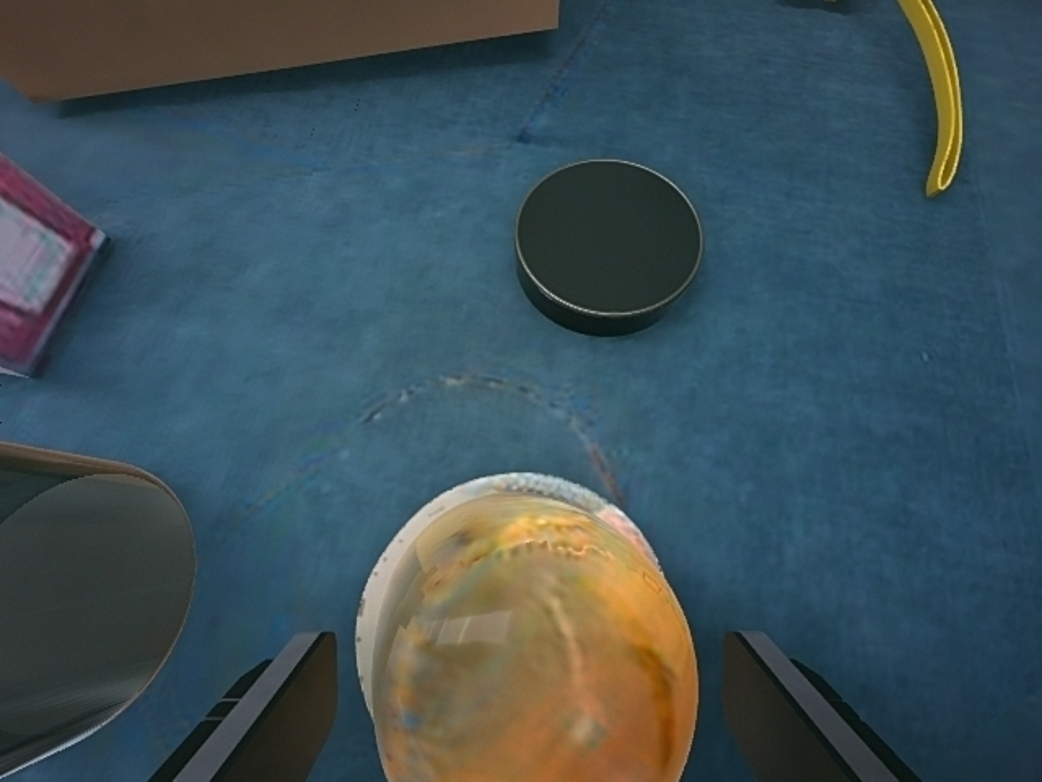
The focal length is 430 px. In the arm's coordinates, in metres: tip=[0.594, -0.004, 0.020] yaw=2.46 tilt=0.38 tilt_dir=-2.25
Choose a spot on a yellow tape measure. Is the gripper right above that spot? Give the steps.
Yellow tape measure: at (941, 51)
Going straight down, the gripper lands at: (528, 633)
Gap right in the picture ≈ 0.171 m
Gap up in the picture ≈ 0.213 m
Picture right, in the arm's axes = (cos(yaw), sin(yaw)) = (cos(2.46), sin(2.46)) = (-0.777, 0.630)
Picture up, in the arm's axes = (-sin(yaw), cos(yaw)) = (-0.630, -0.777)
Move = gap right × picture right + gap up × picture up = 0.171 × (-0.777, 0.630) + 0.213 × (-0.630, -0.777) = (-0.267, -0.058) m
Target = tip + move = (0.594, -0.004) + (-0.267, -0.058) = (0.327, -0.062) m
Length of the move = √((-0.267)² + (-0.058)²) = 0.273 m
Lined up (within 0.02 m)? 0.273 ≥ 0.02, so no
